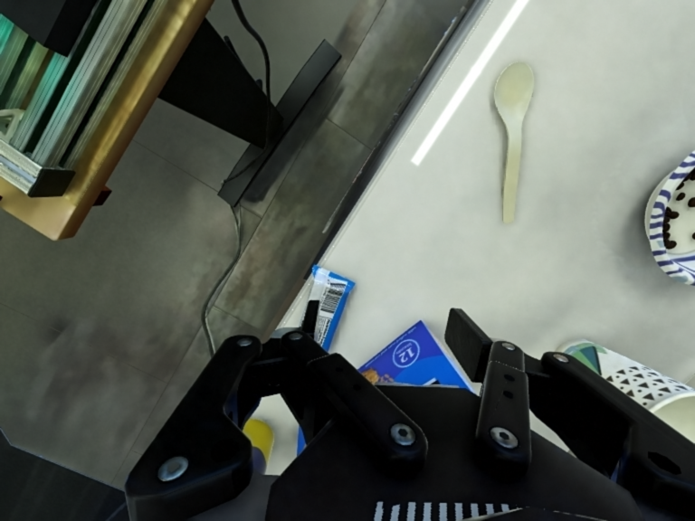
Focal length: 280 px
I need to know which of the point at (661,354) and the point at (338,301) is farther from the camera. Looks like the point at (661,354).
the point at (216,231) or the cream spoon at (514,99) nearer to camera The cream spoon at (514,99) is nearer the lens.
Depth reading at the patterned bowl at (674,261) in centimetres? 29.9 cm, roughly.
